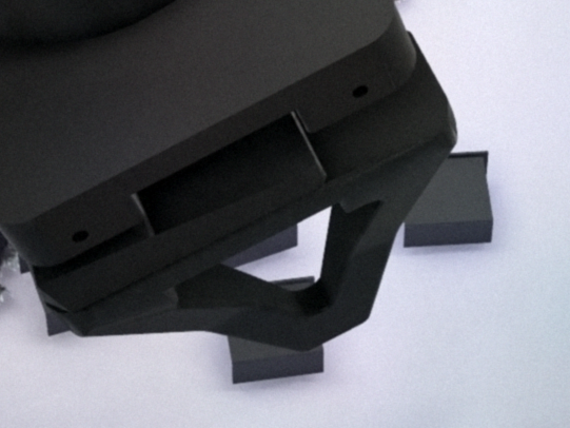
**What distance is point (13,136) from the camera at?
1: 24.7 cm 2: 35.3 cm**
2

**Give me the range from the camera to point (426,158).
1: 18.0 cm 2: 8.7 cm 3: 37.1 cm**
3

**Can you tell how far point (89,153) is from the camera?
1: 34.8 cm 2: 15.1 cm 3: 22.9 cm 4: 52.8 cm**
1

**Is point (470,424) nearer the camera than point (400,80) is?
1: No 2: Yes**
1

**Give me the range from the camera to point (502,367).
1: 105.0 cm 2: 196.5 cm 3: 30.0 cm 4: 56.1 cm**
4

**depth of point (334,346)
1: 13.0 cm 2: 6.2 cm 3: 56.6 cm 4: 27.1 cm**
3

